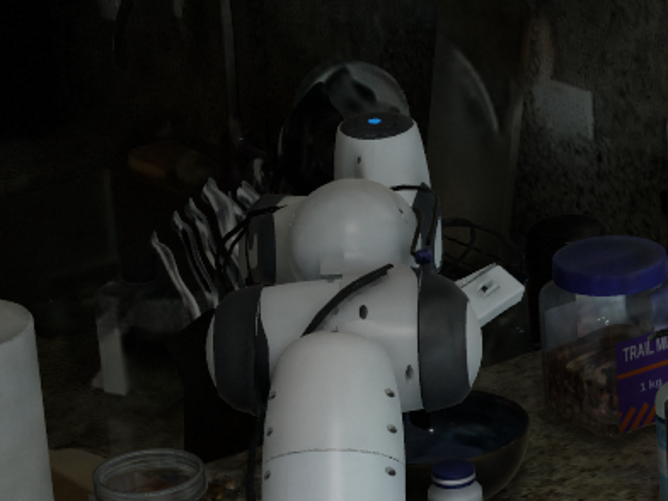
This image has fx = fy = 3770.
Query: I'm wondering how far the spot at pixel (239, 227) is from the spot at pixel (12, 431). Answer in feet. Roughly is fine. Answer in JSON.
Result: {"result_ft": 1}
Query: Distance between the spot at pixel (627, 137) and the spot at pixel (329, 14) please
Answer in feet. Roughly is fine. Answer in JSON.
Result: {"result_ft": 2}
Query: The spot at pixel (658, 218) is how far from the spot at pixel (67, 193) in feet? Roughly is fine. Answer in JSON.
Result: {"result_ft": 3}
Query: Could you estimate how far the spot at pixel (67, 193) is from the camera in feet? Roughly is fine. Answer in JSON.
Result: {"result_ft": 16}
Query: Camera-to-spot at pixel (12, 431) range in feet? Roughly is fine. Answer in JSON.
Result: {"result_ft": 11}
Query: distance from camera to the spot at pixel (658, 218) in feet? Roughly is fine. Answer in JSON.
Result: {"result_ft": 14}
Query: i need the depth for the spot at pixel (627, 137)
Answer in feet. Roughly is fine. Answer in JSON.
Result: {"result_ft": 14}
